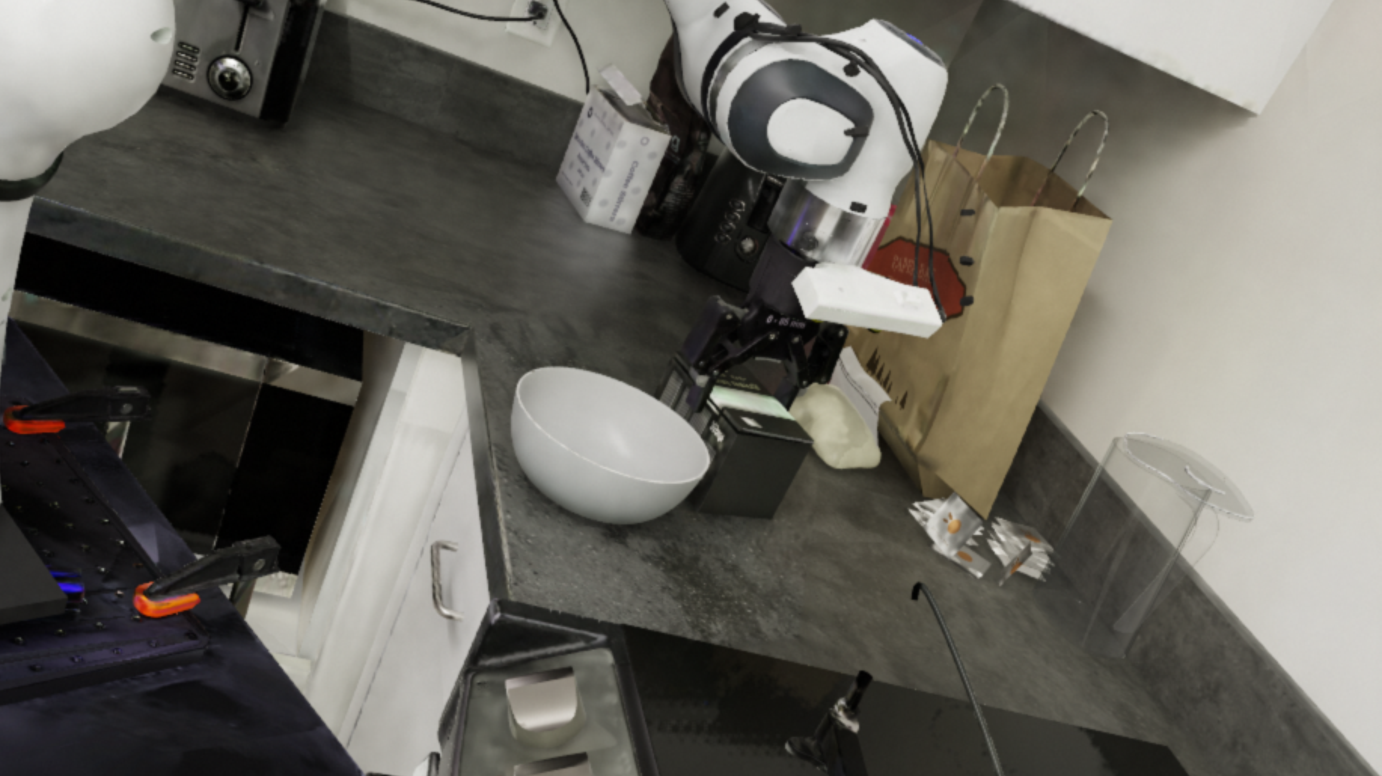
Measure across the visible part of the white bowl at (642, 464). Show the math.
True size ≈ 15.6 cm
Edges: (512, 404), (689, 492)
Size in pixels = sqrt((689 - 512)^2 + (492 - 404)^2) = 198 px
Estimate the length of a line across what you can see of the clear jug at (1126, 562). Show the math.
True size ≈ 10.9 cm
Edges: (1070, 519), (1167, 594)
Size in pixels = sqrt((1167 - 1070)^2 + (594 - 519)^2) = 123 px
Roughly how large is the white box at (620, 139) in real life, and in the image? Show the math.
True size ≈ 17.5 cm
Edges: (592, 222), (638, 91)
Size in pixels = sqrt((638 - 592)^2 + (222 - 91)^2) = 139 px
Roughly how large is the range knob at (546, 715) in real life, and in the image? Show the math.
True size ≈ 4.8 cm
Edges: (538, 672), (552, 747)
Size in pixels = sqrt((552 - 538)^2 + (747 - 672)^2) = 76 px
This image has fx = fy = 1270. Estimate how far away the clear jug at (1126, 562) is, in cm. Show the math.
Depth = focal length * true size / size in pixels = 1270 * 10.9 / 123 = 112.5 cm
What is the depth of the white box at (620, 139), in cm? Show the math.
Depth = focal length * true size / size in pixels = 1270 * 17.5 / 139 = 159.9 cm
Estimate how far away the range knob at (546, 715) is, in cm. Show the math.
Depth = focal length * true size / size in pixels = 1270 * 4.8 / 76 = 80.2 cm
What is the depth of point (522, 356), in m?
1.249
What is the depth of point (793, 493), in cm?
122.9
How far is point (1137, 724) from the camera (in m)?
1.108
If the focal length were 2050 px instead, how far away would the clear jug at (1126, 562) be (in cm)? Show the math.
Depth = focal length * true size / size in pixels = 2050 * 10.9 / 123 = 181.7 cm
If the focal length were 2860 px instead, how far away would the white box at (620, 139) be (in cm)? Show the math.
Depth = focal length * true size / size in pixels = 2860 * 17.5 / 139 = 360.1 cm
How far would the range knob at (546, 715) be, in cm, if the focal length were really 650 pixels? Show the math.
Depth = focal length * true size / size in pixels = 650 * 4.8 / 76 = 41.1 cm
